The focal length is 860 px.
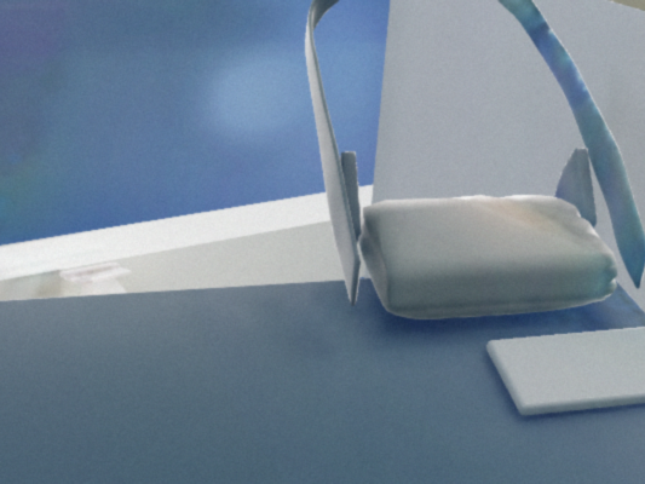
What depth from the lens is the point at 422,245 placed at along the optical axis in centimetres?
59.8

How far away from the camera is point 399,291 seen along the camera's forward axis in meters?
0.57

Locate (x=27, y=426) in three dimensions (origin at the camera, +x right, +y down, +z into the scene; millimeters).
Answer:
(-165, 103, 486)

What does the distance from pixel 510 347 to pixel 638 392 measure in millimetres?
85

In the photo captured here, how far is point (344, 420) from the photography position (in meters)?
0.51

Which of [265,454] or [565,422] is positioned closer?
[265,454]

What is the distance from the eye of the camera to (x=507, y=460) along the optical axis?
48.3 centimetres

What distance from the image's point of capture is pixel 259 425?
498 mm

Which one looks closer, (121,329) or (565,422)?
(565,422)

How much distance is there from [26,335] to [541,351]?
33.9 cm

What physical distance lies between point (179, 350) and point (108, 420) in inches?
3.10

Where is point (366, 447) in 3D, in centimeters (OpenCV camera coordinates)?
(2.5, 11.6, 48.6)

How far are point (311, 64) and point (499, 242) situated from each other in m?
0.20

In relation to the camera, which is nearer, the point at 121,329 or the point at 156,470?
the point at 156,470

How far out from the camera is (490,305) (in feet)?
1.96

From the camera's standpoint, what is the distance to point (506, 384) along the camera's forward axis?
539 mm

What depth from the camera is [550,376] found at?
541 millimetres

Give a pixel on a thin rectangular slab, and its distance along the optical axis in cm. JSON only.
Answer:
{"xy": [533, 369], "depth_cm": 54.7}

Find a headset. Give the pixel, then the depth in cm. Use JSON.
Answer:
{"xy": [419, 252], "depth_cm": 59.0}
